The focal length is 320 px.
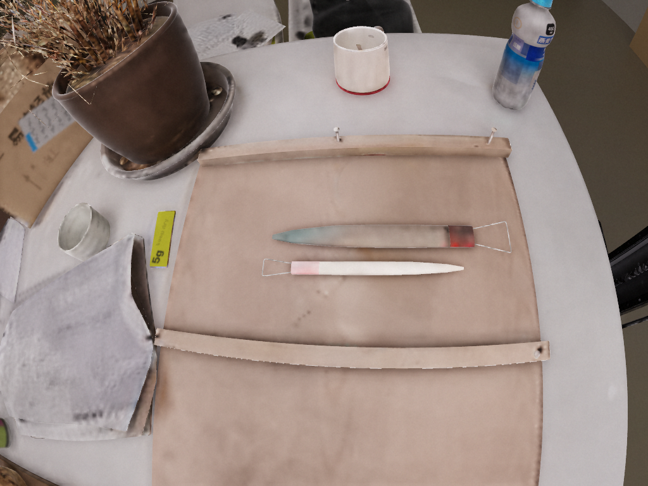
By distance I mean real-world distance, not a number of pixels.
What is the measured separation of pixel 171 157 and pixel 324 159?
0.735ft

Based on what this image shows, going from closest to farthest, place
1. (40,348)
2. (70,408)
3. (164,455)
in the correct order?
(164,455) → (70,408) → (40,348)

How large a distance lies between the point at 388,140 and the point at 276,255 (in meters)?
0.208

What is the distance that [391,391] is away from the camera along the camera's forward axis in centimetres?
30.5

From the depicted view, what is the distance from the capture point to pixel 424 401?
296 millimetres

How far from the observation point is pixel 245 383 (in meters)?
0.327

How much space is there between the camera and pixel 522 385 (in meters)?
0.283

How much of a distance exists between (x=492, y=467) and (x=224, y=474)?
291mm

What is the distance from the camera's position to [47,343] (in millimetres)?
361

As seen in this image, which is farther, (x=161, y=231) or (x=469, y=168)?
(x=161, y=231)

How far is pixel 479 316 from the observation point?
1.056 ft

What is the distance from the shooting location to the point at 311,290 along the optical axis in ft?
1.183

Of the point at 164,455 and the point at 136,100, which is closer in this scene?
the point at 164,455

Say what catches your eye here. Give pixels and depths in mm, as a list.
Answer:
- crumpled grey paper [56,373]: 341 mm
- small cup [85,224]: 451 mm
- mug [357,68]: 429 mm
- dark brown plant pot [132,102]: 346 mm
- small yellow rectangle [166,223]: 428 mm

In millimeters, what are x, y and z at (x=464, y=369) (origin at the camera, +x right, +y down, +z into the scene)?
(148, 133, 302)

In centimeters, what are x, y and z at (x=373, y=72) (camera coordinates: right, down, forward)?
(7.3, -25.5, 43.6)

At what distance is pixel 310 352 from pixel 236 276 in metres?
0.131

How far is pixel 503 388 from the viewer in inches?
11.25
